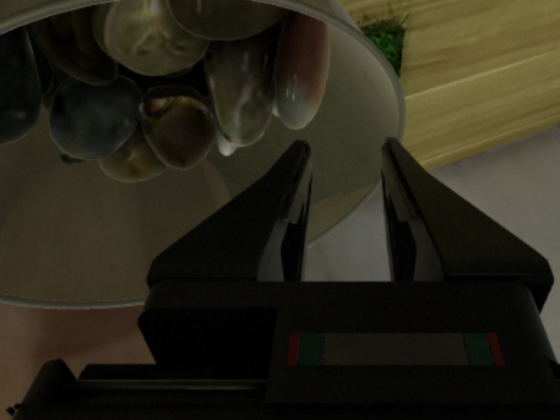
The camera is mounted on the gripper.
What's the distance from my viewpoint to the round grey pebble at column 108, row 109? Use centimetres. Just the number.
18.7
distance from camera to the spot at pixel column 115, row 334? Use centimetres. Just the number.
25.9
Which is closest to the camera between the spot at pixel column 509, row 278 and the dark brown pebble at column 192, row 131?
spot at pixel column 509, row 278
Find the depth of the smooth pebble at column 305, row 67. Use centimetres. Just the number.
17.7
